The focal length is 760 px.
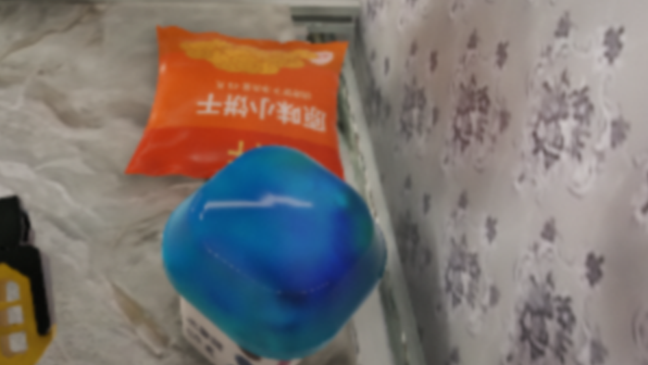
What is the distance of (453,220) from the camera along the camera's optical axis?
0.45 meters

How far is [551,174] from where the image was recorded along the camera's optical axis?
0.34m

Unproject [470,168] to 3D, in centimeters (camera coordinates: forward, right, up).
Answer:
(42.0, 7.6, 0.8)

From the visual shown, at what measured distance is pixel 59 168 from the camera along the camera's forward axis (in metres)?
0.46

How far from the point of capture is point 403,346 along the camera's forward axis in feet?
1.65

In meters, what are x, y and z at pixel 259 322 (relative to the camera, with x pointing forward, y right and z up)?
(0.318, -0.027, -0.057)

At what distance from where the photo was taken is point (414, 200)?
0.50m

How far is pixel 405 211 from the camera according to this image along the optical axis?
1.706ft

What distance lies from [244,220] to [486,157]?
0.14 m

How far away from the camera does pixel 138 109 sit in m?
0.50

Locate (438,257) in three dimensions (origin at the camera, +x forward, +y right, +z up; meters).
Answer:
(0.468, 0.065, -0.043)

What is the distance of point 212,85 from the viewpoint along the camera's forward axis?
1.583ft

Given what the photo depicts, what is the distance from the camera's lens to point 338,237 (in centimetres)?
33.1
